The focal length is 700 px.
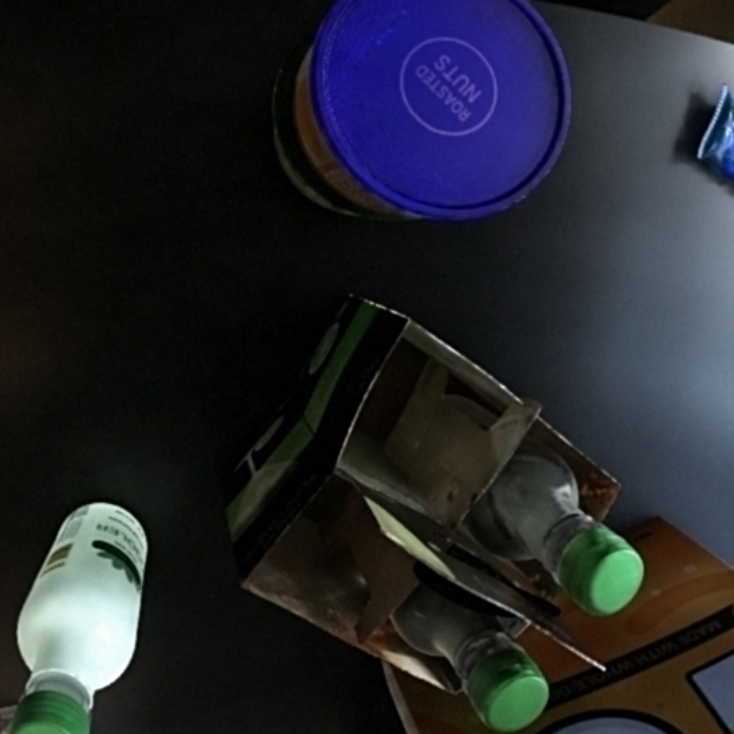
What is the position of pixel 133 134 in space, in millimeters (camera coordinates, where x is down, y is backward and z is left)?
(-112, -307, 107)

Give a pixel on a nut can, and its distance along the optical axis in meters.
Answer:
[465, 137], 0.217 meters

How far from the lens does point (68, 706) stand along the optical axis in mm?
187

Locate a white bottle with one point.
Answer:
(107, 550)

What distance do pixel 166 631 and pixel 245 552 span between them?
0.140 m

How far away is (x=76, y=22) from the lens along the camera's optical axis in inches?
11.41

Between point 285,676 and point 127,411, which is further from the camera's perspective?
point 285,676

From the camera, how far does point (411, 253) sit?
0.348 m

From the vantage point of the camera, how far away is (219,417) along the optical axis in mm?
340

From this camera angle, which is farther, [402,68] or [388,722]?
[388,722]

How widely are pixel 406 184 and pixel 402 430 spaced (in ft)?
0.508

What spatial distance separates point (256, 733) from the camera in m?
0.378

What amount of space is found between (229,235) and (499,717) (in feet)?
0.786

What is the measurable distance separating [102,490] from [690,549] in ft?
1.078

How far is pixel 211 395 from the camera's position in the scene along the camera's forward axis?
0.337 m

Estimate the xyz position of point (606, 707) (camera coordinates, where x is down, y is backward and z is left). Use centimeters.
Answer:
(14.5, -27.2, -11.1)

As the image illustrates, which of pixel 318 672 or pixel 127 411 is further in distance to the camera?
pixel 318 672

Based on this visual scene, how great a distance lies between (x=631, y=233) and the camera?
37.6 centimetres

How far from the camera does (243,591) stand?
0.359 meters

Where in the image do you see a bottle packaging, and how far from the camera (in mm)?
[323, 525], 349 mm
